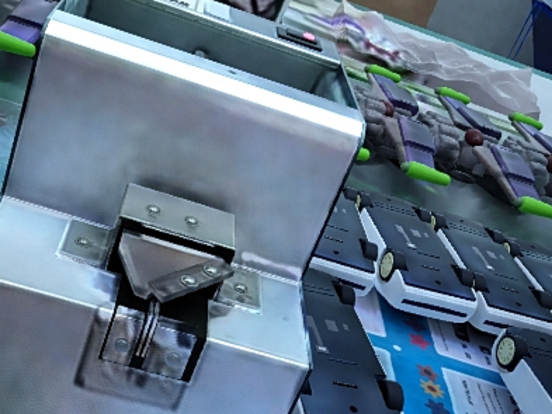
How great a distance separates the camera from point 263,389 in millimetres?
281

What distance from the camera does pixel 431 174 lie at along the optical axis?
670 millimetres

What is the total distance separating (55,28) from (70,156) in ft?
0.153

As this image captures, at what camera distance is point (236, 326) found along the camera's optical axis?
0.284m

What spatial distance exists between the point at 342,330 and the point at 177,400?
0.131m

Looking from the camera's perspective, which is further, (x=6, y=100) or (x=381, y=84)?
(x=381, y=84)

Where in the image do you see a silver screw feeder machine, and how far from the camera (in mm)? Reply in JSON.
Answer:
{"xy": [156, 306], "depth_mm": 270}

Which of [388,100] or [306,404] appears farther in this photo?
[388,100]

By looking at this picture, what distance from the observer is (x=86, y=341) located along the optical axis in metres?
0.269

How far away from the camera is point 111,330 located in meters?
0.266

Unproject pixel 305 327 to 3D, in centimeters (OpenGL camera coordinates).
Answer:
(1.1, -4.4, -29.8)

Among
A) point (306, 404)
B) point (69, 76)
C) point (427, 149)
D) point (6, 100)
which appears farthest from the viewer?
point (427, 149)

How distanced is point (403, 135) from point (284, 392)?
47.9 centimetres

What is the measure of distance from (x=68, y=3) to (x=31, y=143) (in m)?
0.062

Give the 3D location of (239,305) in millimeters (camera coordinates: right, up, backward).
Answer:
(-13, -36, -293)

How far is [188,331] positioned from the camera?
0.270 metres

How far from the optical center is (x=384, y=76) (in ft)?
2.984

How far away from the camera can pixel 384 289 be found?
18.86 inches
